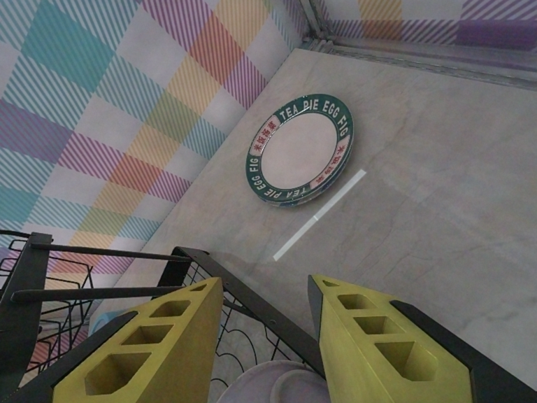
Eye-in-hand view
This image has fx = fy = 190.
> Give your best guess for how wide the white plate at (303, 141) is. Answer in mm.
197
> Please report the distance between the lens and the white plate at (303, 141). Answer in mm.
322
